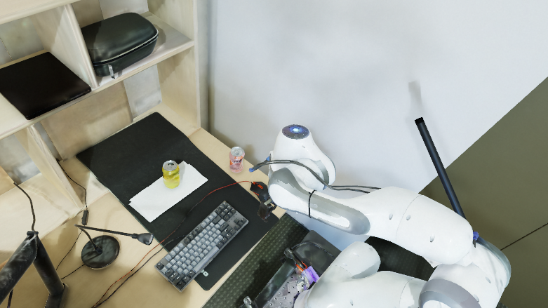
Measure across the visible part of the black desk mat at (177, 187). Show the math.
True size ≈ 40.5 cm
Edge pixels: (141, 224), (208, 157)
Size in pixels = √((208 - 141)² + (224 - 157)²) = 95 px
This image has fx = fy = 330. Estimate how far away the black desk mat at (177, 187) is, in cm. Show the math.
Depth = focal length × true size / size in pixels = 330 × 40.5 / 95 = 140.7 cm
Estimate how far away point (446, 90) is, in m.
1.126
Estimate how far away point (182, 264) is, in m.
1.162
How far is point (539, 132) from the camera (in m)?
1.408
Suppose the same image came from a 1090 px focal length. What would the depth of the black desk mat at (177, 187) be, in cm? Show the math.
Depth = focal length × true size / size in pixels = 1090 × 40.5 / 95 = 464.7 cm
